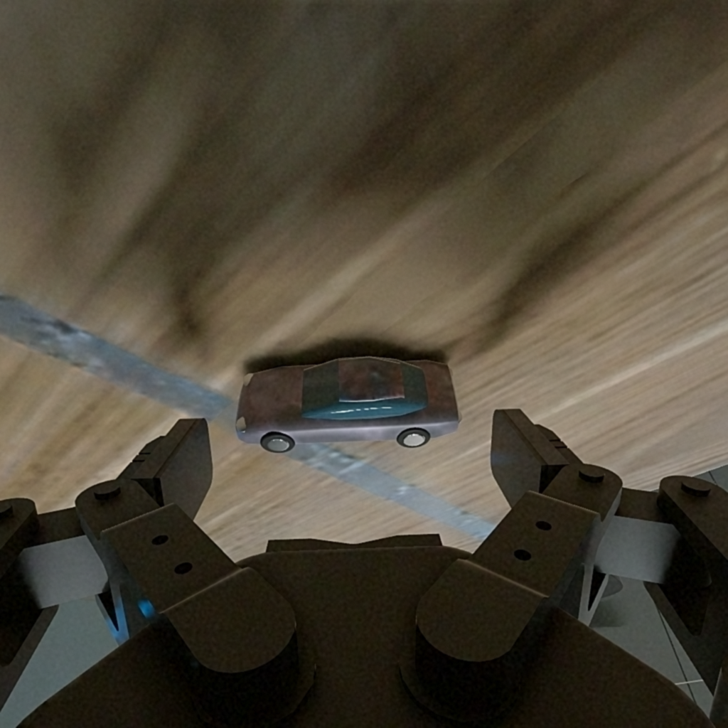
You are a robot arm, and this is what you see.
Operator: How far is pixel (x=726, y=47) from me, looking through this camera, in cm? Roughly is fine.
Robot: It's 10 cm away.
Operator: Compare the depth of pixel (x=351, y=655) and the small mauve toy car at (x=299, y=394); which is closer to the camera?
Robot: Pixel (x=351, y=655) is closest.
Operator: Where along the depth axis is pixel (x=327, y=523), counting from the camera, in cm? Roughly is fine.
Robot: I'd estimate 27 cm.
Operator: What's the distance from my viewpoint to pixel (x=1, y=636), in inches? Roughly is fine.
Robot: It's about 4 in away.
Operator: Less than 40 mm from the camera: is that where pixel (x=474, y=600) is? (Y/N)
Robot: N
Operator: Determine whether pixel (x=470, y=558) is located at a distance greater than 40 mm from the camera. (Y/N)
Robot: Y
